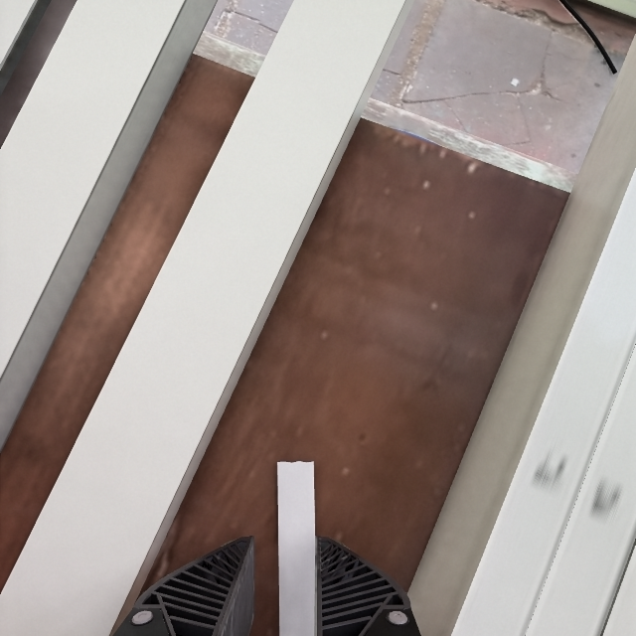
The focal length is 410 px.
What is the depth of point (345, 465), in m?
0.160
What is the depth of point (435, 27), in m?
1.351
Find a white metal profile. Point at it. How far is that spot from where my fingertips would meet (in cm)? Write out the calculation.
Where the fingertips would meet: at (284, 575), depth ≈ 14.1 cm
White metal profile: at (118, 502), depth ≈ 14.1 cm
Ahead = object depth − fingertip depth = 14.1 − 14.1 = 0.0 cm
Right of the fingertips ≈ -5.8 cm
Down from the fingertips ≈ -2.5 cm
Total distance = √(ahead² + right² + down²) = √(0.0² + (-5.8)² + (-2.5)²) = 6.3 cm
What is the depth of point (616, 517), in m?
0.117
